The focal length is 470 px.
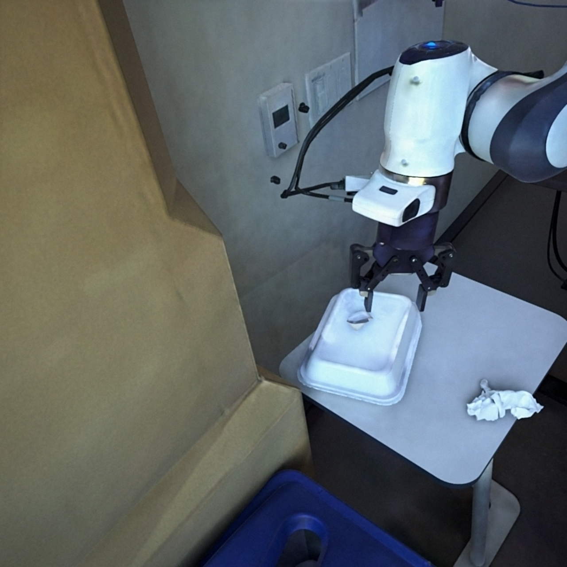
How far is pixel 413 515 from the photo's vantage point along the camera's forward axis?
1.20 m

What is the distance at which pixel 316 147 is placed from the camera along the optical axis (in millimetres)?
1067

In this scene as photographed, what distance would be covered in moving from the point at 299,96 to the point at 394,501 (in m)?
1.02

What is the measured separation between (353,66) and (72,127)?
89.2cm

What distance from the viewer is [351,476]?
1298 mm

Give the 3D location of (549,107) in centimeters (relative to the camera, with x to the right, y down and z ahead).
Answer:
(25.8, -17.1, 45.7)

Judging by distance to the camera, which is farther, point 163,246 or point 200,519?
point 200,519

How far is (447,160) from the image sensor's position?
1.766 feet

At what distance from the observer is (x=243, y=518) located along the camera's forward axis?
2.039 feet

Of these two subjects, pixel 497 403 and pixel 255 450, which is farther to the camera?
pixel 497 403

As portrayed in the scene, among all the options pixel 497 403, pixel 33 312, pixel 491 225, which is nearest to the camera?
pixel 33 312

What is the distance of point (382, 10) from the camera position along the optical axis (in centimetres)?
108.0

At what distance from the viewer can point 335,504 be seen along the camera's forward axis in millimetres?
622

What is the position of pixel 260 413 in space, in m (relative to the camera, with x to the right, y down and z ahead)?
(-0.030, 0.170, 0.618)

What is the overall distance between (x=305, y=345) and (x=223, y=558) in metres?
0.38

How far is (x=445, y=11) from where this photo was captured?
133.2cm

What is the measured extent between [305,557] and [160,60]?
80.0 centimetres

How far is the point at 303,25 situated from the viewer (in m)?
0.91

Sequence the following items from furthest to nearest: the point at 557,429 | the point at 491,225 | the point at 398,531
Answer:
the point at 491,225 > the point at 557,429 > the point at 398,531

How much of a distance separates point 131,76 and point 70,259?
151mm

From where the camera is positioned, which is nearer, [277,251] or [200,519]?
[200,519]

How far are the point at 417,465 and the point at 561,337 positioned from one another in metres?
0.35

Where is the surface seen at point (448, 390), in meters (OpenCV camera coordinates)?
(0.259, 0.168, 0.738)
